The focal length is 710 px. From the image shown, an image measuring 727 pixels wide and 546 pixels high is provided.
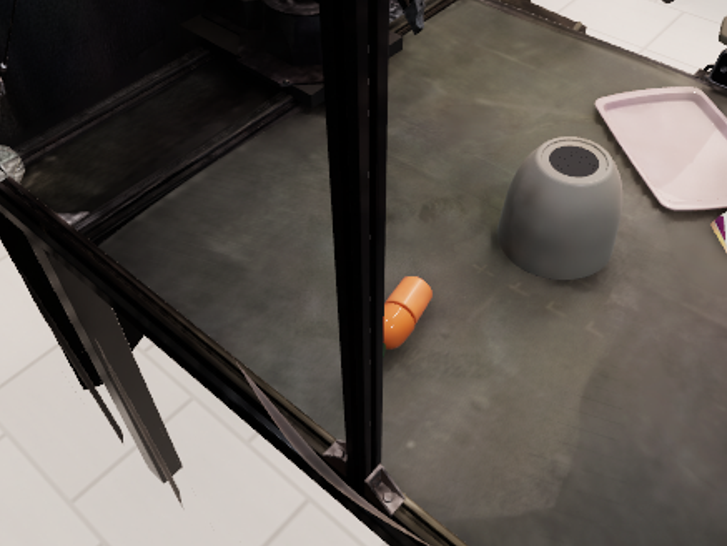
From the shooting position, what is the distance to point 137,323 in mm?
724

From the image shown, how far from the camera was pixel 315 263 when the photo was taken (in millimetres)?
761

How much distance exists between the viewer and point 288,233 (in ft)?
2.594

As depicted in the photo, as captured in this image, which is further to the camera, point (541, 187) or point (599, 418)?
point (541, 187)

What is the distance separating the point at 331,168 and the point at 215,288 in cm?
43.7

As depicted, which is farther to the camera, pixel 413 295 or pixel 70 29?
pixel 70 29

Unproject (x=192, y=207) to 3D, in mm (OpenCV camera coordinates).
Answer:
(-199, -76, 821)

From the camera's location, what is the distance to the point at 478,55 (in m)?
1.020

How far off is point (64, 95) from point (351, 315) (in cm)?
69.8

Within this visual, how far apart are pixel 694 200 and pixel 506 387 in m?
0.345

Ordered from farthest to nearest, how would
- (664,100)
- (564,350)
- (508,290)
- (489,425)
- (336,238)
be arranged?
(664,100) → (508,290) → (564,350) → (489,425) → (336,238)

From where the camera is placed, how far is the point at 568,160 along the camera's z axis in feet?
2.293

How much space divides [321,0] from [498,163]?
623 millimetres

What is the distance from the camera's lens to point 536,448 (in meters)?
0.617

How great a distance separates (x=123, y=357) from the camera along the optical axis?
3.651 ft

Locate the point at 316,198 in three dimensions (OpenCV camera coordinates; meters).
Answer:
(-0.054, -0.087, 0.827)

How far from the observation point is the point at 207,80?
3.254ft
